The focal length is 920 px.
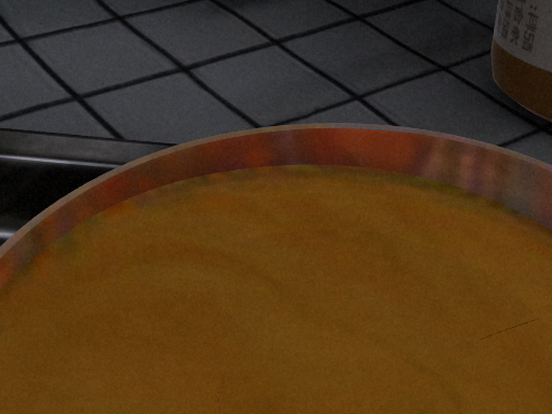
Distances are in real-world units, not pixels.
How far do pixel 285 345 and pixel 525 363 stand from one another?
0.124 ft

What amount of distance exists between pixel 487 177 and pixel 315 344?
0.168ft

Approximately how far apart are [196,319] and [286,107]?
0.16m

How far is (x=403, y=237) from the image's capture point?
0.541 feet

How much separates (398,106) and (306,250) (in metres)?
0.15

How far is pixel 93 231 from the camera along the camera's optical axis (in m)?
0.16

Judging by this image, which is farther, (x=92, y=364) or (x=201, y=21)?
(x=201, y=21)

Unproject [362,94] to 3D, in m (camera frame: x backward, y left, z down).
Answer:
(-0.305, -0.029, -0.037)

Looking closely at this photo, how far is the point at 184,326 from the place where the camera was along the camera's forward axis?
0.486 feet

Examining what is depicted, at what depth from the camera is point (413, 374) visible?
139 mm

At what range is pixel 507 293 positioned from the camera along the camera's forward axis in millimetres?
154

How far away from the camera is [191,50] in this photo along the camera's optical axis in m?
0.33

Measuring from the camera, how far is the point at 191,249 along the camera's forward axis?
0.529 feet

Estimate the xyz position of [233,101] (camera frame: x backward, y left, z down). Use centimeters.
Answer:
(-30.0, 1.4, -3.4)

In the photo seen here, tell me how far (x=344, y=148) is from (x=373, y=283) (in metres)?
0.03

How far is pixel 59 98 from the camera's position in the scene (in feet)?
0.98

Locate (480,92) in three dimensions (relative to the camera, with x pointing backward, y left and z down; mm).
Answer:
(-307, -69, -39)

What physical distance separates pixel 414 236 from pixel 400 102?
14.2cm

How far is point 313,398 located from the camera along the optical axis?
13.6 centimetres
